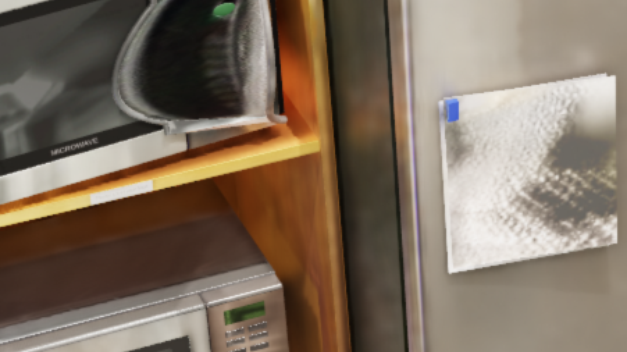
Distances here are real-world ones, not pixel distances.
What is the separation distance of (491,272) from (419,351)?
15.1cm

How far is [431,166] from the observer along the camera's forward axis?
3867 millimetres

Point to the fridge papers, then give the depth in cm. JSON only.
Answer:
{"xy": [547, 148], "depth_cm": 387.1}

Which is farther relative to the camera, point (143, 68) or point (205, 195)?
point (205, 195)

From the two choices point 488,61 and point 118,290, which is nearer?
point 488,61

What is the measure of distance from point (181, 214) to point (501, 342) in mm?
651

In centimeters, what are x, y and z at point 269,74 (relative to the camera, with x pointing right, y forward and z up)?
(-5.9, 406.4, 13.4)

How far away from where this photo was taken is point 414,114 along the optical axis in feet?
12.549

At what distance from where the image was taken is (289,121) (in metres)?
4.217

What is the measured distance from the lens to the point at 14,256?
14.514 feet

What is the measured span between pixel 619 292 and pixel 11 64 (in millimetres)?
848

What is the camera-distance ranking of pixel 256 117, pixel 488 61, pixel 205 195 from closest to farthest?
pixel 488 61
pixel 256 117
pixel 205 195

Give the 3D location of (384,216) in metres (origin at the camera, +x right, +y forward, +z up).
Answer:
(0.093, 4.044, -0.053)

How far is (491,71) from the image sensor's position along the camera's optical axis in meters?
3.818

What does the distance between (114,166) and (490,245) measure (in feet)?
1.720

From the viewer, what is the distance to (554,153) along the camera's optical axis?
3876 millimetres

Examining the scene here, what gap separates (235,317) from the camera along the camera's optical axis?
4315 mm

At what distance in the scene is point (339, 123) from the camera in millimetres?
4155
